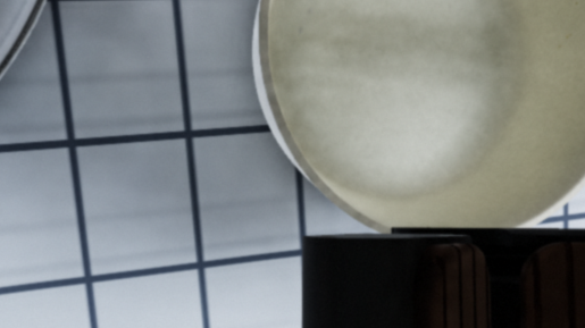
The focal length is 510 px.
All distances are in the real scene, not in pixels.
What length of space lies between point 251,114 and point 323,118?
0.99 inches

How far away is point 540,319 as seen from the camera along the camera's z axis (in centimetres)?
6.1

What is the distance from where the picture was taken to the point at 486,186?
0.169m

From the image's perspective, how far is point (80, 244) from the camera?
0.564ft

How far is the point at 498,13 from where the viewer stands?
0.611 ft

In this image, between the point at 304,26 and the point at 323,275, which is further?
the point at 304,26

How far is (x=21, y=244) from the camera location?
0.552ft

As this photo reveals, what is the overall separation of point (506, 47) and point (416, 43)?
34mm

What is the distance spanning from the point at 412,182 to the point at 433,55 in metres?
0.047

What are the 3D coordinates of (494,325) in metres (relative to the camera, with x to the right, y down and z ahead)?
(0.026, 0.021, 0.066)

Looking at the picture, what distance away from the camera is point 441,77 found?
0.618 feet

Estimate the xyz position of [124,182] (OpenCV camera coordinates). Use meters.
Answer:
(-0.057, 0.006, 0.173)

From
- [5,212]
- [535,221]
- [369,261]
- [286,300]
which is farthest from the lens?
[286,300]

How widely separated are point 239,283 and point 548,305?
5.35 inches

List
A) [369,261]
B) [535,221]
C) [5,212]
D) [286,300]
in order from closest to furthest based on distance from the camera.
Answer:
[369,261], [535,221], [5,212], [286,300]

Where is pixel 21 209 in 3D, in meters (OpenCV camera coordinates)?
(-0.088, 0.015, 0.167)

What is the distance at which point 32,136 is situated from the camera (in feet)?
0.545

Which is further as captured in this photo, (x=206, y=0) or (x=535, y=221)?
(x=206, y=0)

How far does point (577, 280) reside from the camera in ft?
0.197

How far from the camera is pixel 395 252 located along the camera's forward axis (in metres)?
0.046

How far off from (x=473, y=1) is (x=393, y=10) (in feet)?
0.101
